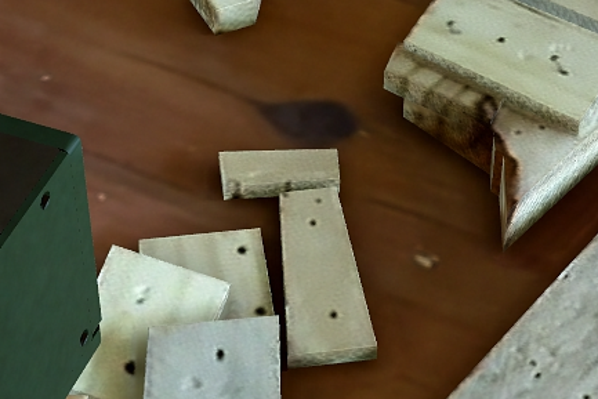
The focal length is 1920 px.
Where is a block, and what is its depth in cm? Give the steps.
Position in the image: (311, 309)
Edges: (283, 280), (357, 272)
Span in the image = sqrt((357 - 283)^2 + (280 - 272)^2) = 74 px
Real span: about 2.8 cm
Distance = focal length * real span / span in the image = 1920 * 2.8 / 74 = 72.6 cm
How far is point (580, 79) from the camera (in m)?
0.752
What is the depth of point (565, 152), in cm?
73.4
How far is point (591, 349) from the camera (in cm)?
66.6
